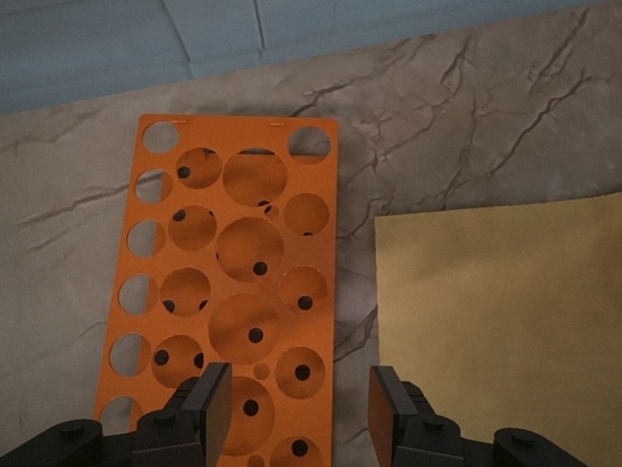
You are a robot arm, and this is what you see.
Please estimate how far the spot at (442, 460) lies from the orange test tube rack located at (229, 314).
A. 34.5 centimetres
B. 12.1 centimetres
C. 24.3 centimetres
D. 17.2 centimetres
D
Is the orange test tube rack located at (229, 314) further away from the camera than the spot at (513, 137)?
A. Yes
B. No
B
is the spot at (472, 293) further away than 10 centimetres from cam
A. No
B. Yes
B
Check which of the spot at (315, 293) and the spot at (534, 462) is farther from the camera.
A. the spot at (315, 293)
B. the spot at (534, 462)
A
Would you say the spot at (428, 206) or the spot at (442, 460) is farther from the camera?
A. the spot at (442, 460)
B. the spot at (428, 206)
B
